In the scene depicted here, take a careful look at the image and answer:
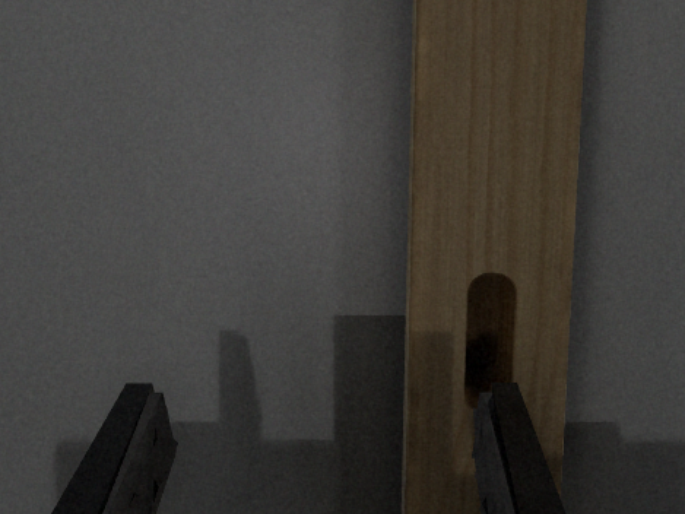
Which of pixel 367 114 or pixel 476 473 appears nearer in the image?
pixel 476 473

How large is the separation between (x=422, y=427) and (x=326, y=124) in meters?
0.072

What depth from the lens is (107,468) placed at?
97 mm

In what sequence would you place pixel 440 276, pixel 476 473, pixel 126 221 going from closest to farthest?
pixel 476 473
pixel 440 276
pixel 126 221

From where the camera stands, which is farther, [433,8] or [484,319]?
[484,319]

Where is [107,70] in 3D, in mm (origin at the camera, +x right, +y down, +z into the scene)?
(-55, -43, 154)

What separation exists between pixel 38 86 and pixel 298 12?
63 mm

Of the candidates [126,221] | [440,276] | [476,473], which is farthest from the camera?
[126,221]

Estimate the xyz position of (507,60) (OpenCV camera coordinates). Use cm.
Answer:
(3.3, -3.9, 12.8)

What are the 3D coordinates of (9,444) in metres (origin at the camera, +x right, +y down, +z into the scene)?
(-0.083, 0.047, 0.168)

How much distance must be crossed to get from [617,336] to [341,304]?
68 millimetres

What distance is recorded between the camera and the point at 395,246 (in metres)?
0.156

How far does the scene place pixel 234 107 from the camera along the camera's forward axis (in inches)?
6.05

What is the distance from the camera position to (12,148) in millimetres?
158

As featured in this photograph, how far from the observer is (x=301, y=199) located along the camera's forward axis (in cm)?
15.6

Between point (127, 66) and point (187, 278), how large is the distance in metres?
0.051

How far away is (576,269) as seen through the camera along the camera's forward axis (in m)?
0.155

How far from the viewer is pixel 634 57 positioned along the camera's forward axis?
0.147 m

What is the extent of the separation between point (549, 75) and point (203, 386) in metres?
0.108

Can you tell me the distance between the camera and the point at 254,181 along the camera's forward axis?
156mm

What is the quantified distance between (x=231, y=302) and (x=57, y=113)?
60 mm

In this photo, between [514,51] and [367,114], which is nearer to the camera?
[514,51]

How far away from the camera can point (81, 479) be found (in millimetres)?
95
